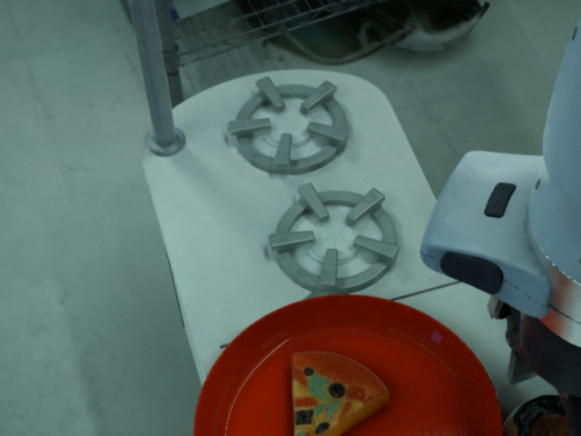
The orange pizza slice toy @ (328, 408) sits 0.70m from the camera.
The photo places the surface at (74, 430) at a depth of 1.64m.
Looking through the camera, the surface at (421, 290) is about 0.77m away.
The camera sees the surface at (286, 26) at a depth of 2.11m.
